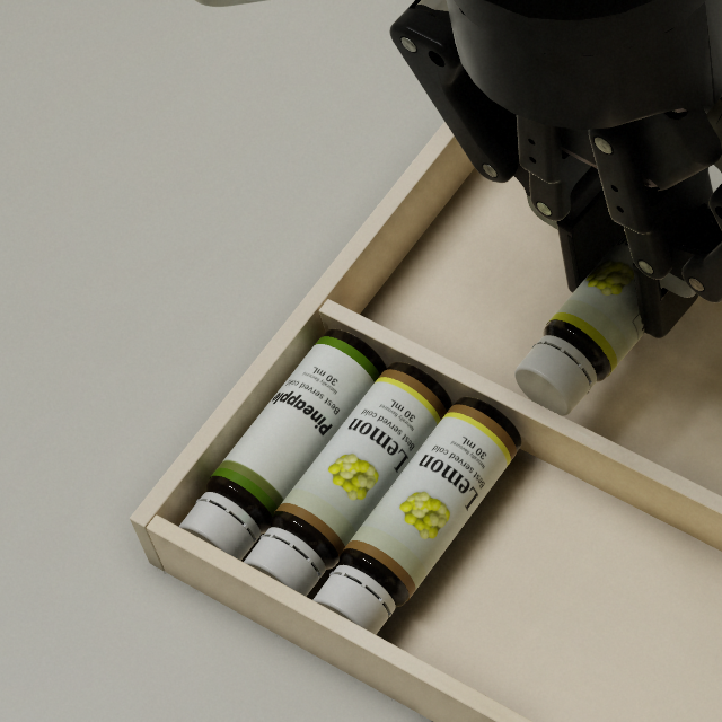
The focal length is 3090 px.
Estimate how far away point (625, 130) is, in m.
0.814
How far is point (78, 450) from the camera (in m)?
0.938
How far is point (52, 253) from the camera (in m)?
0.980
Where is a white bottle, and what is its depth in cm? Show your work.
Position in the image: (609, 317)
Edge pixels: (582, 283), (642, 334)
Size in the image = √((642 − 582)² + (334 − 283)²) = 79 px
Actual size ≈ 2.3 cm
Depth = focal length × actual size / size in the image = 3090 × 2.3 / 79 = 90.0 cm
